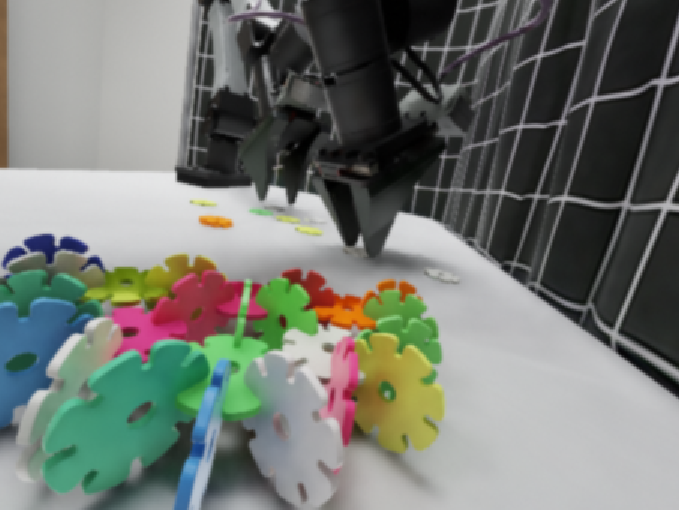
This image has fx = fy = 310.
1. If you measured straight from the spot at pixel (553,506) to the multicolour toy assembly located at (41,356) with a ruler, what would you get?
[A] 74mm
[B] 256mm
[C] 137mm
C
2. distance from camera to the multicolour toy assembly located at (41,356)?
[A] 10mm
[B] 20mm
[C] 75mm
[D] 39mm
C
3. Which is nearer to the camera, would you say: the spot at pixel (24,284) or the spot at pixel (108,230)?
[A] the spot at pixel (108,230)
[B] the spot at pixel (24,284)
B
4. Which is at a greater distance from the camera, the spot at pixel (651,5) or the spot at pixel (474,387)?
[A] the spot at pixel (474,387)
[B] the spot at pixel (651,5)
B
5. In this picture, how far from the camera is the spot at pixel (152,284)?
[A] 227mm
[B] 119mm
B
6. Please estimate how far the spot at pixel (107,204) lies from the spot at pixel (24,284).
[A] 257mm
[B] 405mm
A
